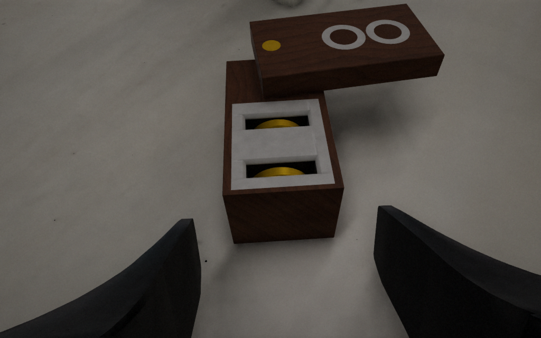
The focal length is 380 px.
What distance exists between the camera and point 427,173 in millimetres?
178

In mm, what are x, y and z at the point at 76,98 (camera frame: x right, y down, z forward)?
(-112, -41, 220)

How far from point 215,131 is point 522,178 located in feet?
0.488

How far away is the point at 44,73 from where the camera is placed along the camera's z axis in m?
0.235

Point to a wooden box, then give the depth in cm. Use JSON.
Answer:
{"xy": [395, 50], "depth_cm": 15.8}

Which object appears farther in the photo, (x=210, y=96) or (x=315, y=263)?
(x=210, y=96)

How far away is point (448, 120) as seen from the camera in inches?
7.82

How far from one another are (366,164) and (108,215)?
12.1 centimetres

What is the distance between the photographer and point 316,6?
27.4cm

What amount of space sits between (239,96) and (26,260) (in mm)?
111

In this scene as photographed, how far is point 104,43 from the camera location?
254mm

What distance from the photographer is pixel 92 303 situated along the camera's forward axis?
0.071m

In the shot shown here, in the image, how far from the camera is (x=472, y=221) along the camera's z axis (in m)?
0.162

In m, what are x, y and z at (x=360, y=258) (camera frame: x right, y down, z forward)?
(0.036, 0.036, 0.153)

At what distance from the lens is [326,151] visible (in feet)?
0.460

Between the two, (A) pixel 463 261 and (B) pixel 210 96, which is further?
(B) pixel 210 96

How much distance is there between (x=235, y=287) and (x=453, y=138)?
130mm
